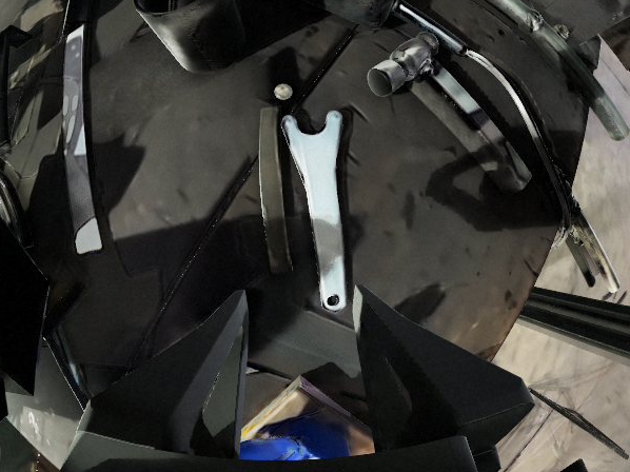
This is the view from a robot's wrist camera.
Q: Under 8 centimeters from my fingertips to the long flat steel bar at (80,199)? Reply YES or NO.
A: NO
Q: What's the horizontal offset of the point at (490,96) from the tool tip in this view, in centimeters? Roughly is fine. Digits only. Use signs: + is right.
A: 17
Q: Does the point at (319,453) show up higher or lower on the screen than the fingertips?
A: lower
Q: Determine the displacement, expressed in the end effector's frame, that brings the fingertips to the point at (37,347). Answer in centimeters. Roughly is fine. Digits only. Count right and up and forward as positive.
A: [-18, -7, 1]
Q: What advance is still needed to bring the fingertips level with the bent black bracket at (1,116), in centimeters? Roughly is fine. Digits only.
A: 13
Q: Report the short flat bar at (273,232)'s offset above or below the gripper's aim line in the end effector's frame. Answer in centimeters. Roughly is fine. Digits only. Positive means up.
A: -2
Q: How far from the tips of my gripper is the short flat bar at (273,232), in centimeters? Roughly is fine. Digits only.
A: 9
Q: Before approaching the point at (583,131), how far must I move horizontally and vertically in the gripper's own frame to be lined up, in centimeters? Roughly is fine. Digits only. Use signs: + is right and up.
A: [31, 7]
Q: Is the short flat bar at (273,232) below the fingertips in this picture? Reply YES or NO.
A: NO
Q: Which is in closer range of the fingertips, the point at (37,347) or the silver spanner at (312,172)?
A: silver spanner at (312,172)
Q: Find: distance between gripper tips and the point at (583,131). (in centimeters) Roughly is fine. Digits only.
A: 34
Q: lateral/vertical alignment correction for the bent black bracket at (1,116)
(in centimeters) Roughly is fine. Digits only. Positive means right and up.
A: [-28, 8]
